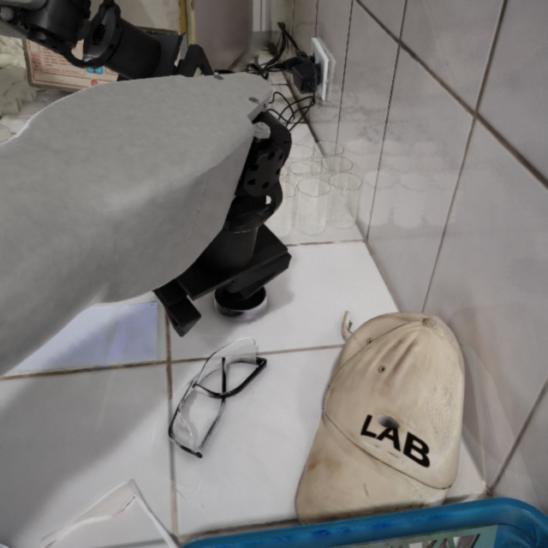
farther object (the beige cap at pixel (x=385, y=402) | the safety glasses at pixel (x=247, y=348)):
the safety glasses
nearest pick (the glass beaker at pixel (x=336, y=215), the spot at pixel (x=128, y=327)):
the spot at pixel (x=128, y=327)
the black power adapter at pixel (x=308, y=79) z-depth:
976 mm
the spot at pixel (x=511, y=512) distance to camera:
450 mm
depth of the spot at pixel (x=513, y=547):
462 mm
